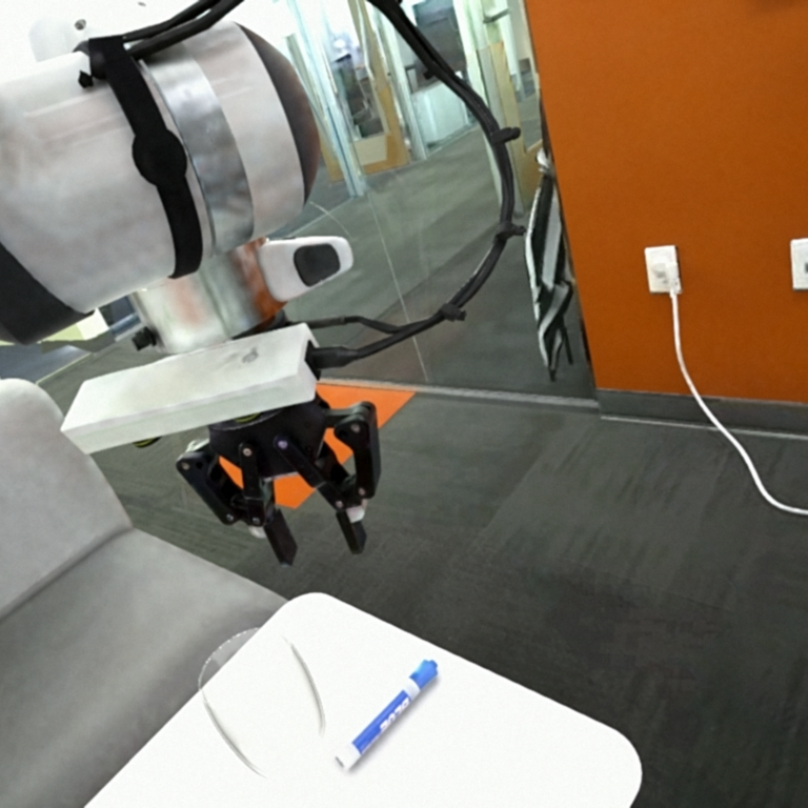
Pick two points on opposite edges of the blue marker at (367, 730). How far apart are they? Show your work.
Physical size ≈ 9.4 cm
Opposite edges: (338, 763), (414, 681)
Size in the image = √((414 − 338)² + (763 − 681)²) = 112 px
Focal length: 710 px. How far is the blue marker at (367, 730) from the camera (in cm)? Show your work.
Distance = focal length × physical size ÷ size in the image = 710 × 9.4 ÷ 112 = 59.6 cm
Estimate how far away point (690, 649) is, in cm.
131.5
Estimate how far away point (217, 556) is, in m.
2.031
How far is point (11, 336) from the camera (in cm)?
27.6
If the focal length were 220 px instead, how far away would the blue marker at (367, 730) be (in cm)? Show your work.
Distance = focal length × physical size ÷ size in the image = 220 × 9.4 ÷ 112 = 18.5 cm
